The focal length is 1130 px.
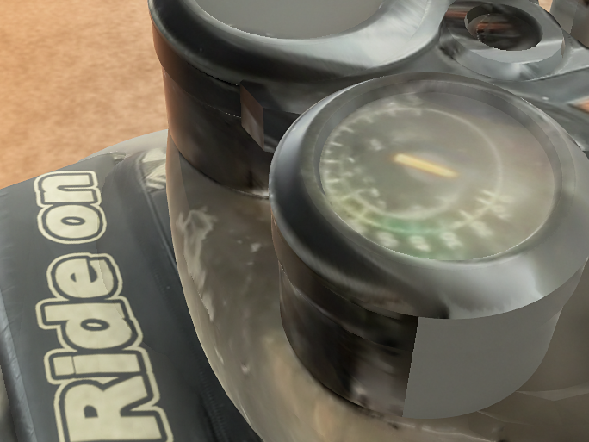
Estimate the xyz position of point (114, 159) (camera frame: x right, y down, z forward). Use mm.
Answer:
(-89, -30, 562)

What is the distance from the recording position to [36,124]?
201.2 cm

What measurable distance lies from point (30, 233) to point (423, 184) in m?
0.258

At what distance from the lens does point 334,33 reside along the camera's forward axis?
15.25 inches

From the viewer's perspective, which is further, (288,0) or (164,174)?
(164,174)

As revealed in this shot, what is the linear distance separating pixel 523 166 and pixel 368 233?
56mm

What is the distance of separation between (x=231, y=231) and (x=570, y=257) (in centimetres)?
13.7

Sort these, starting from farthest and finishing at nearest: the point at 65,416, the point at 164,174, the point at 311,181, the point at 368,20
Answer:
the point at 164,174
the point at 65,416
the point at 368,20
the point at 311,181

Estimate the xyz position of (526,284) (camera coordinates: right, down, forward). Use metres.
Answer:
(0.065, 0.018, 0.314)

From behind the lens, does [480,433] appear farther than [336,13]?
No

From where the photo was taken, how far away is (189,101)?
16.01 inches

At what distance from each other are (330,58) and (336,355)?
3.97 inches

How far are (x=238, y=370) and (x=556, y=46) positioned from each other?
157 mm

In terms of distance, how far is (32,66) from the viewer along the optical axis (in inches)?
83.25

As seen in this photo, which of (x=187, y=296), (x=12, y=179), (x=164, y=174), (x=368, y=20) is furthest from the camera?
(x=12, y=179)

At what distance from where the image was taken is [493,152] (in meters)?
0.345

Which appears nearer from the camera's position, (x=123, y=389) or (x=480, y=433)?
(x=480, y=433)

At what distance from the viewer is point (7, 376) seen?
0.493 metres

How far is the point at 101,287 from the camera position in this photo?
504 millimetres

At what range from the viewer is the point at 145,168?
0.547m

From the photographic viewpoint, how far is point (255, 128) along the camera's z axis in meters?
0.382

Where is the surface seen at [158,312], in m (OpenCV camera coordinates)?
(-0.059, 0.040, 0.491)

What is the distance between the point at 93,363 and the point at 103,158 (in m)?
0.126
